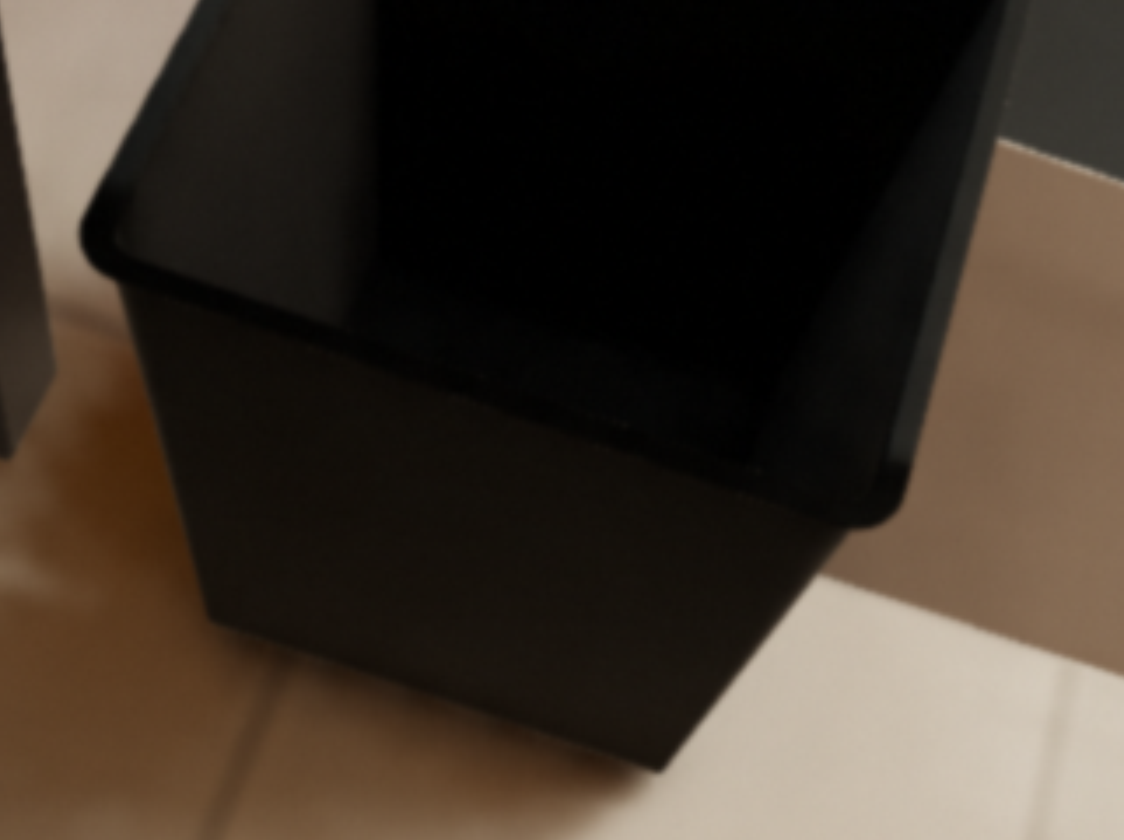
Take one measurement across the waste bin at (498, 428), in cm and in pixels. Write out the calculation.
Real span ≈ 24.0 cm
Edge pixels: (137, 112), (934, 378)
Span in pixels = √((934 - 137)² + (378 - 112)²) = 840 px
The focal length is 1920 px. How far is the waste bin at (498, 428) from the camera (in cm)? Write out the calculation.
Distance from the camera = focal length × real span / span in pixels = 1920 × 24.0 / 840 = 54.9 cm
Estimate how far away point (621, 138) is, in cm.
75.1
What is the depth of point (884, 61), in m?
0.688
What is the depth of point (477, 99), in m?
0.754
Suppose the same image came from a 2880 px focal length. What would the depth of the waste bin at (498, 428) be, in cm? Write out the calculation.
Distance from the camera = focal length × real span / span in pixels = 2880 × 24.0 / 840 = 82.3 cm
